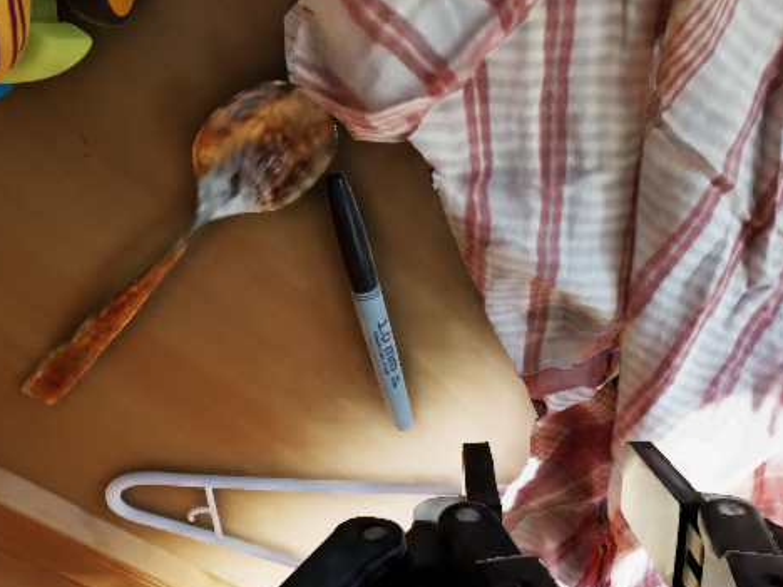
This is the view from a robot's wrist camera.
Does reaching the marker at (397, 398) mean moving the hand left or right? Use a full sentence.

For alignment with the marker at (397, 398), the direction of travel is left.

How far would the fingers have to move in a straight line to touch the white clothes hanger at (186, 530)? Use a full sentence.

The distance separating the white clothes hanger from the fingertips is 26.6 centimetres.

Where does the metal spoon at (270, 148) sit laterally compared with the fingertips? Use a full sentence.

Taken left-right from the claw, the metal spoon is located 9.2 centimetres left.

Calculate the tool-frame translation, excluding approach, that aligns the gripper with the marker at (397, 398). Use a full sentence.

The in-plane displacement from the gripper axis to the marker at (397, 398) amounts to 5.0 centimetres left and 2.0 centimetres down.

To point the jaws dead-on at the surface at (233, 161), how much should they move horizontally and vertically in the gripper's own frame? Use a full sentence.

The gripper is lined up with the surface at (233, 161) once it moves 10.6 centimetres left and 8.5 centimetres up.

